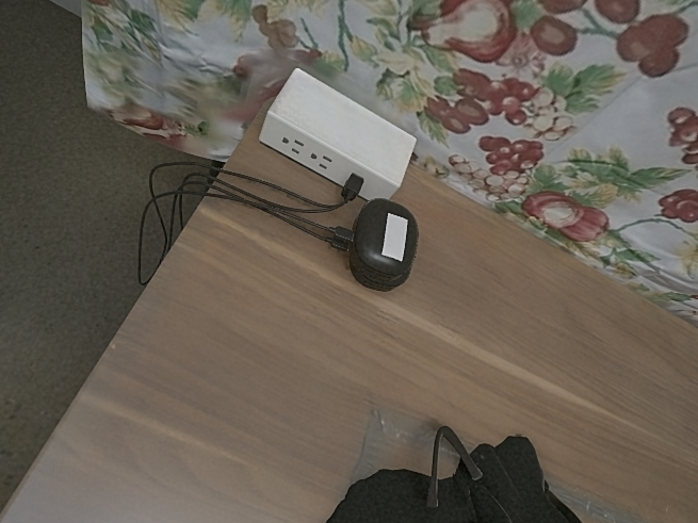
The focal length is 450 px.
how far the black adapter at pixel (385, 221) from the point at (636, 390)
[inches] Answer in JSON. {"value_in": 14.4}
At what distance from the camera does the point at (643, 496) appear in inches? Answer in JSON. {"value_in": 18.2}
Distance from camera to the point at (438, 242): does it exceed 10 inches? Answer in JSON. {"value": true}
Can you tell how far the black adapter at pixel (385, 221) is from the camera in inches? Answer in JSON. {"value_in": 15.6}
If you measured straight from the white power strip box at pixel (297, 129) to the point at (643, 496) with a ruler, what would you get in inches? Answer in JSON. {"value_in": 19.8}
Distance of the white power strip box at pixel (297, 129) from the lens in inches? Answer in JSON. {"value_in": 16.3}
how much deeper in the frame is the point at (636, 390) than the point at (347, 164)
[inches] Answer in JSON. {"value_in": 3.2}
